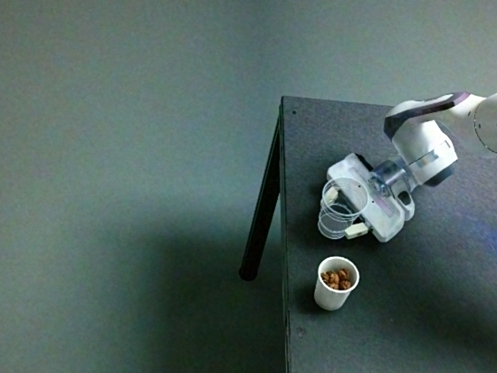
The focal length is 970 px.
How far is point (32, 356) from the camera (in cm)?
266.0
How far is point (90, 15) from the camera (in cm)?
336.8
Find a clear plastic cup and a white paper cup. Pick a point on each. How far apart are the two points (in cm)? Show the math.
Clear plastic cup: pixel (357, 196), depth ≈ 203.6 cm
White paper cup: pixel (327, 295), depth ≈ 194.0 cm
Difference in the image plane ≈ 21.5 cm
Depth difference = 203.6 − 194.0 = 9.6 cm
Total distance = √(difference in the image plane² + depth difference²) = √(21.5² + 9.6²) = 23.5 cm
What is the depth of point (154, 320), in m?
2.78
